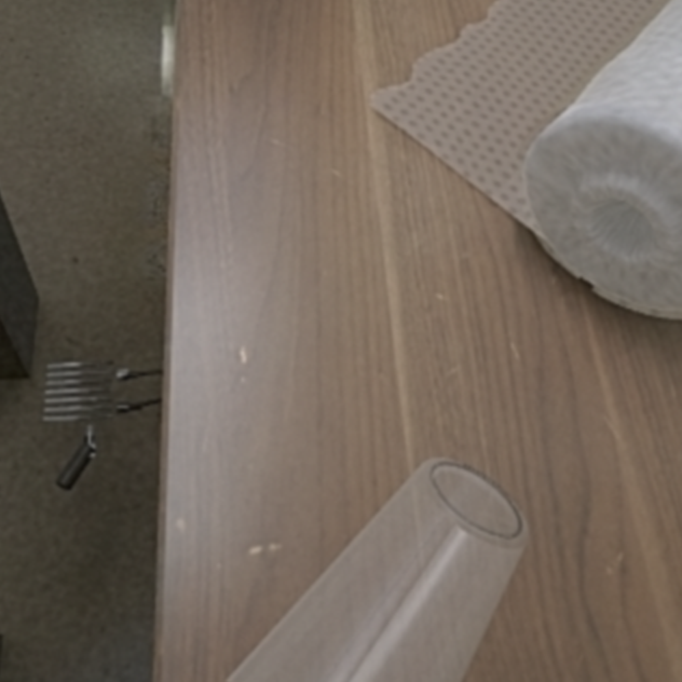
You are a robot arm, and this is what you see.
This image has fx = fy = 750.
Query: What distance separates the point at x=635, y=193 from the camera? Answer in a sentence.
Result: Measured from the camera, the point at x=635, y=193 is 326 mm away.
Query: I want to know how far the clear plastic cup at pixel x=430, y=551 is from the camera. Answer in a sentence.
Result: Looking through the camera, the clear plastic cup at pixel x=430, y=551 is about 276 mm away.
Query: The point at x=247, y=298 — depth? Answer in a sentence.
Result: Looking through the camera, the point at x=247, y=298 is about 363 mm away.
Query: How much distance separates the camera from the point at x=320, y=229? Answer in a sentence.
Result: From the lens, the point at x=320, y=229 is about 385 mm away.
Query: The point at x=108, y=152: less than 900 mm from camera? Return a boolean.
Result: False
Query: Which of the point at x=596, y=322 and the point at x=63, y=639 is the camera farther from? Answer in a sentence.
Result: Between the point at x=596, y=322 and the point at x=63, y=639, the object deeper in the scene is the point at x=63, y=639.
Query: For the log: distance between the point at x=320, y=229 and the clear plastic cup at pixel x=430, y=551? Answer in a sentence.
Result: Going straight from the point at x=320, y=229 to the clear plastic cup at pixel x=430, y=551 covers 177 mm.
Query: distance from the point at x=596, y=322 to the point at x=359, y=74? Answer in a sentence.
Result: Going straight from the point at x=596, y=322 to the point at x=359, y=74 covers 199 mm.
